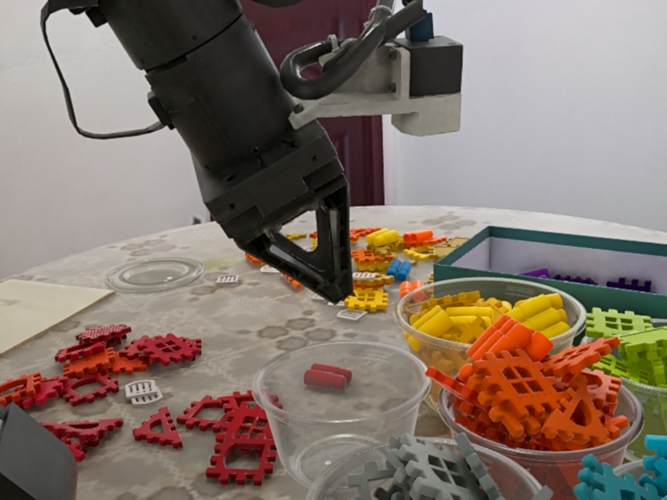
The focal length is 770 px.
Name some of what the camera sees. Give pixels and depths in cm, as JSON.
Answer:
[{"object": "red gable", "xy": [162, 414], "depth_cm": 72.3}, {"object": "red arch panel", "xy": [88, 398], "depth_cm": 76.1}, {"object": "cream rectangular slab", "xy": [22, 304], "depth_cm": 103.1}, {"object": "clear round lid", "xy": [182, 272], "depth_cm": 114.0}]

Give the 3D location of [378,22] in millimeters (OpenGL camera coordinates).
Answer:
(21, 108, -362)

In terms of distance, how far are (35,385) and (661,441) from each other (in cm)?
58.7

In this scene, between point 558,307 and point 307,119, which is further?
point 558,307

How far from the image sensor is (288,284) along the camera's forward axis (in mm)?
1073

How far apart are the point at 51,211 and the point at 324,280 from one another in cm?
200.6

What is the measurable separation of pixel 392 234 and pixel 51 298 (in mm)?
483

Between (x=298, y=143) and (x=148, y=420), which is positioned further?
(x=148, y=420)

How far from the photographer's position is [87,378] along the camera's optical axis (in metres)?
0.803

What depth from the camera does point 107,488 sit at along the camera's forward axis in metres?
0.625

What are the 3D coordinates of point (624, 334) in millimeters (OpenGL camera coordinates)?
(242, -71, -640)

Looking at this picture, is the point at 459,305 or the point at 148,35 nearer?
the point at 148,35

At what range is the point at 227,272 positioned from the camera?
1137 millimetres

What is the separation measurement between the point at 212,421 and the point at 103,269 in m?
0.545

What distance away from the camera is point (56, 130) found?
7.235ft

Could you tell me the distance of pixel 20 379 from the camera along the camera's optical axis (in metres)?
0.793

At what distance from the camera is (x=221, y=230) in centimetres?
136.0

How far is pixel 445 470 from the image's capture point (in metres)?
0.449
